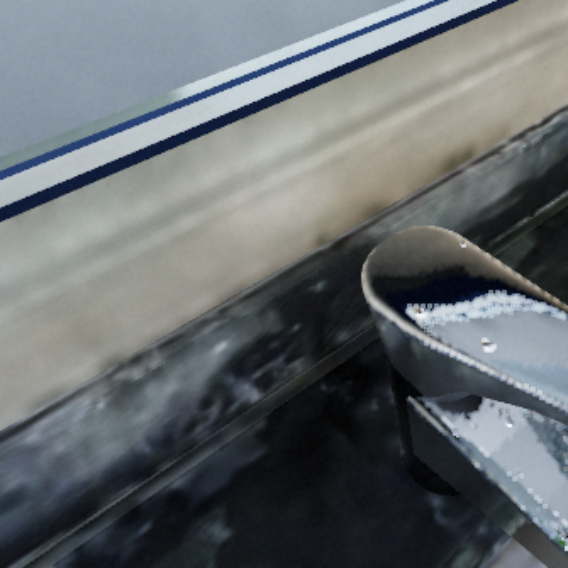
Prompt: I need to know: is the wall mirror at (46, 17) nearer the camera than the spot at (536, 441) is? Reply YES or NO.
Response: YES

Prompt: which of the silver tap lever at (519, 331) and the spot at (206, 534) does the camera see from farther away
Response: spot at (206, 534)

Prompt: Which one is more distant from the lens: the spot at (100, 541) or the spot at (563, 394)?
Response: spot at (100, 541)

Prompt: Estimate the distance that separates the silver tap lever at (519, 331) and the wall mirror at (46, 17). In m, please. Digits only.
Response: 0.151

